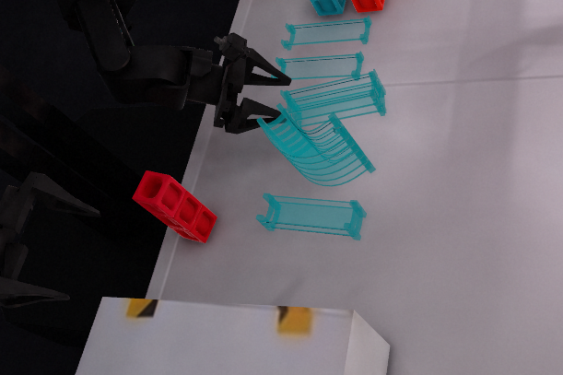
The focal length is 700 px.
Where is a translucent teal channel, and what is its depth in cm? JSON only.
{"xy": [321, 91], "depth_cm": 102.8}
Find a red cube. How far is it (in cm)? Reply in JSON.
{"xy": [168, 191], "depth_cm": 93.5}
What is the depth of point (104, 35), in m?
0.964
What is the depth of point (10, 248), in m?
0.814
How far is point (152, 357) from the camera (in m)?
0.796
